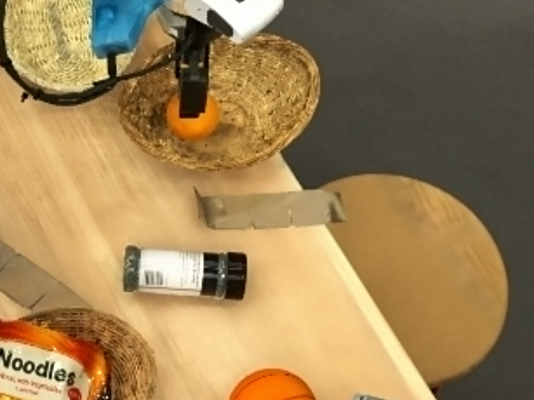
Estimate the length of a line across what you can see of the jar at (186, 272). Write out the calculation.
Physical size ≈ 10.4 cm
Edge pixels: (123, 269), (227, 275)
Size in the image = √((227 − 123)² + (275 − 269)²) = 104 px
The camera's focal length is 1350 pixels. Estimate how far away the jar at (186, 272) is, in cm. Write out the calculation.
Distance = focal length × physical size ÷ size in the image = 1350 × 10.4 ÷ 104 = 135.0 cm
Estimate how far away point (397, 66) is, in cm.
293.1
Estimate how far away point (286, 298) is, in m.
1.43
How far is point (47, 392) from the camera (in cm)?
125.0
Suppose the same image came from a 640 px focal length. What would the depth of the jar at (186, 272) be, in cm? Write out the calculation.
Distance = focal length × physical size ÷ size in the image = 640 × 10.4 ÷ 104 = 64.0 cm
